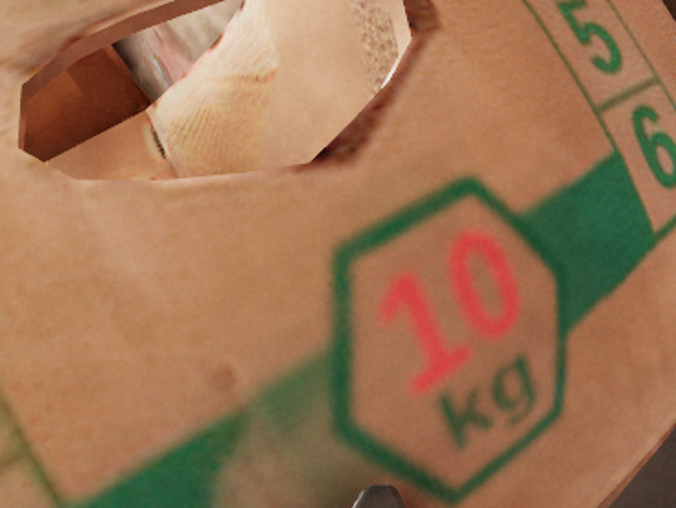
- Any idea how far the surface at [151, 150] is from the surface at [581, 363]? No need to be exact.
- I get 48 cm.
- depth from camera for the surface at [65, 332]
No need to be exact.
- Roughly 9 cm from the viewpoint.
- depth check: the surface at [39, 190] vs the surface at [581, 363], which is farther
- The surface at [581, 363] is further.
- Is the surface at [65, 118] more than 90 cm from where the picture was taken? (yes/no)
- No.
- How far is it from the surface at [489, 383] over to the surface at [65, 332]? No need to be exact.
- Somewhere around 7 cm.
- Based on this photo, what's the distance between the surface at [65, 118] and the surface at [474, 223]? No need to be exact.
- Looks like 55 cm.
